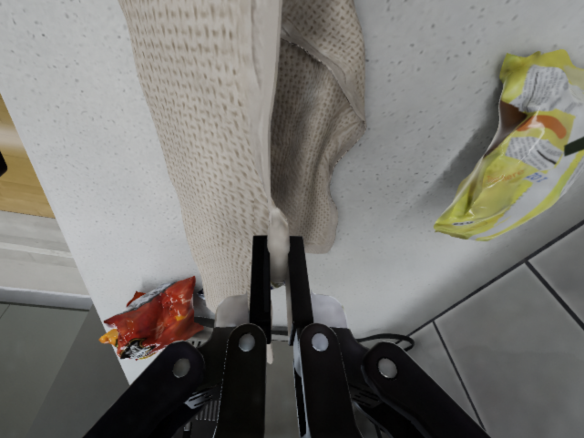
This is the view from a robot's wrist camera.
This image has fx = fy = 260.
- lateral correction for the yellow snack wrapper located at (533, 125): right
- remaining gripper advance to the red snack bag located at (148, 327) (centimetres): 7.5
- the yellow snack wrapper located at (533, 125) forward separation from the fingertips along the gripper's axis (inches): 3.9
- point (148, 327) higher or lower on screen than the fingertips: lower
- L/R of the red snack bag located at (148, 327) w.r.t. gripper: left
